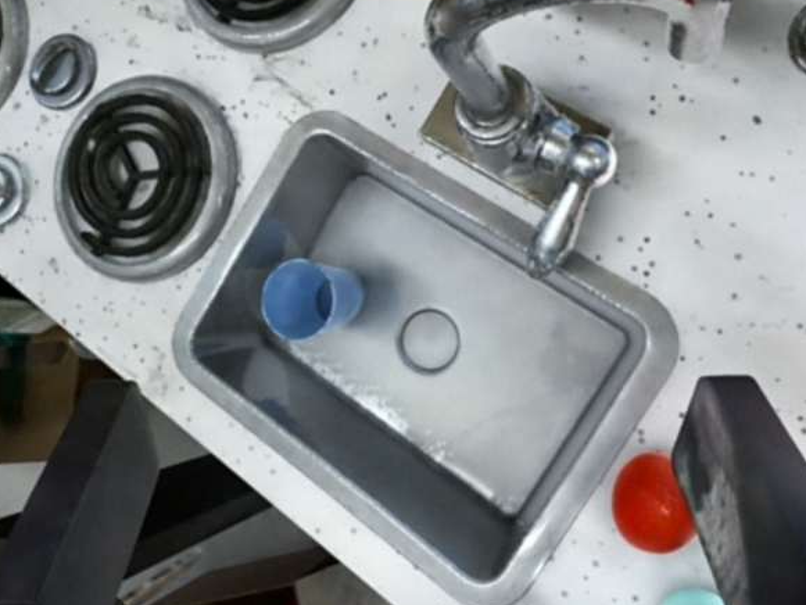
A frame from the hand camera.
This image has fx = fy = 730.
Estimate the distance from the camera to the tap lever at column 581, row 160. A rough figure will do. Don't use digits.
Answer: Thirty-three centimetres
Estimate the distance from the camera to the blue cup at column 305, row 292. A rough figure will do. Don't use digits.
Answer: Forty-eight centimetres
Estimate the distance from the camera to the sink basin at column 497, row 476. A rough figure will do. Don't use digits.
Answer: Forty-four centimetres
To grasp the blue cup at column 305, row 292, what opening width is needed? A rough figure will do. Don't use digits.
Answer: Five centimetres
